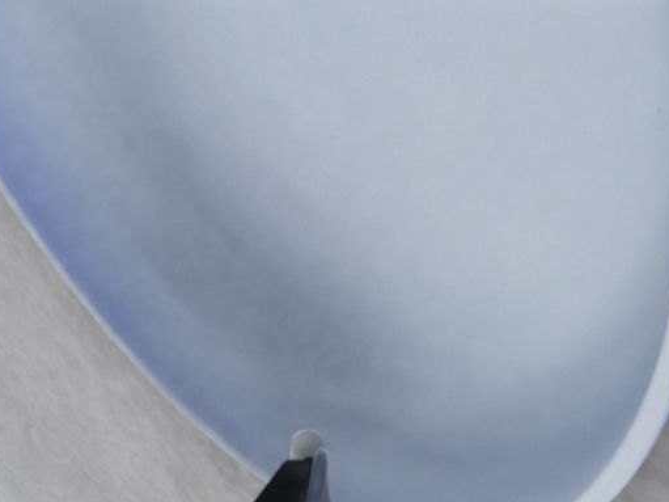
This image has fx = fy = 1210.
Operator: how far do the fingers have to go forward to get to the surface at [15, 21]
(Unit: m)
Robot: Approximately 0.166 metres
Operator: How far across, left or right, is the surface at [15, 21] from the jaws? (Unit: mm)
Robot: Left: 98 millimetres
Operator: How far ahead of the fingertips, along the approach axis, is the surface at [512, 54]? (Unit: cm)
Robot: Approximately 8.3 centimetres
